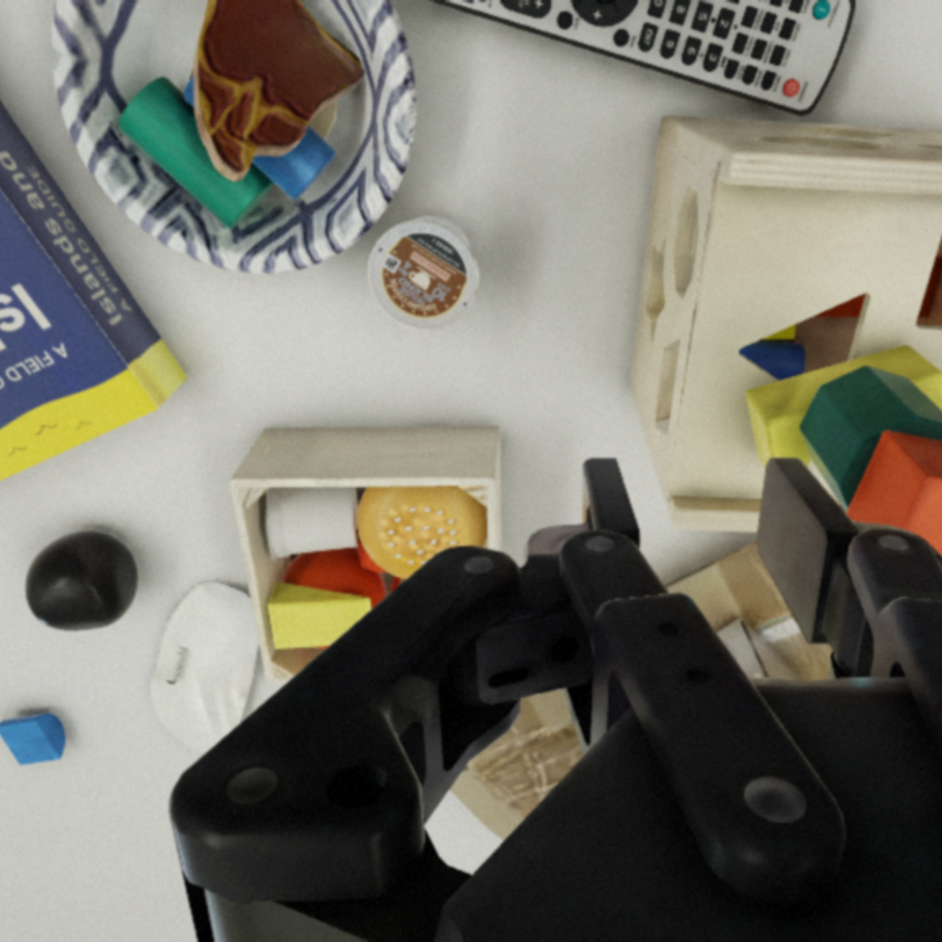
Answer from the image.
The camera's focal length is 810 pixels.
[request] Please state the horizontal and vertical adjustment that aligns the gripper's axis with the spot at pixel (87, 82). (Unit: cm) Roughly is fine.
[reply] Approximately 22 cm to the left and 9 cm up.
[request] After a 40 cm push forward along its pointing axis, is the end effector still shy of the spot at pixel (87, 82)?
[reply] Nope.
